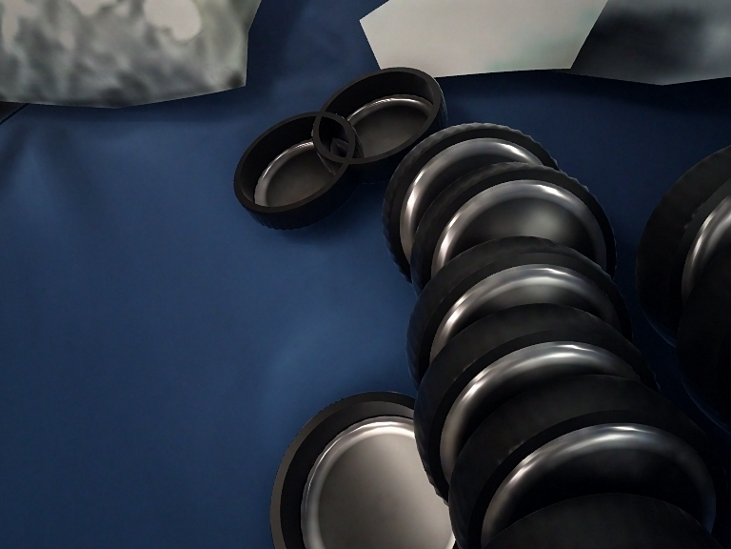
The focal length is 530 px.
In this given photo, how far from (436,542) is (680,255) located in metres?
0.09

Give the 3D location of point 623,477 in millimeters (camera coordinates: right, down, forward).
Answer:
(49, 39, 102)

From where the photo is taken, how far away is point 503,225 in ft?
0.46

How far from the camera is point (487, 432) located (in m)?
0.11

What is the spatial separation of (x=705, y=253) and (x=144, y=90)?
282mm

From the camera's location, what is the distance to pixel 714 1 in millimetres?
171

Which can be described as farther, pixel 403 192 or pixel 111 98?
pixel 111 98

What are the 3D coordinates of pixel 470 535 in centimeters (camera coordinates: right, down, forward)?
(2.1, 5.2, 10.7)

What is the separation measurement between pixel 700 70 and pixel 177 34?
9.10 inches

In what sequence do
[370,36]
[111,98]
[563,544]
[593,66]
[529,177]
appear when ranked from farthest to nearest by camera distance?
[111,98] → [370,36] → [593,66] → [529,177] → [563,544]

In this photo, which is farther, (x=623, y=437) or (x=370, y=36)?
(x=370, y=36)

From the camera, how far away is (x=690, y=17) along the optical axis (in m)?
0.18

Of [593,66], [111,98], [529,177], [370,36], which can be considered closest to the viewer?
[529,177]

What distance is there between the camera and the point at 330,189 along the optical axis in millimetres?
205

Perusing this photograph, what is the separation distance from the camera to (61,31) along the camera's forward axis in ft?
0.92

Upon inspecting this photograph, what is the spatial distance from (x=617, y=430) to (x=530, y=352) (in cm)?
2.2

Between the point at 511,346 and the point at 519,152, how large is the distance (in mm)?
66

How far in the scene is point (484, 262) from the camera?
12.4 centimetres

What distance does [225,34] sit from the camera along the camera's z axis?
0.28 meters

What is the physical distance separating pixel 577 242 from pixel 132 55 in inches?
9.78

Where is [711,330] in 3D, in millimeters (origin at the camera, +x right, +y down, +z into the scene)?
(71, 11, 109)

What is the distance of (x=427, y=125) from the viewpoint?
204 millimetres

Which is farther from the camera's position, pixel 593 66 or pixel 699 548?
pixel 593 66
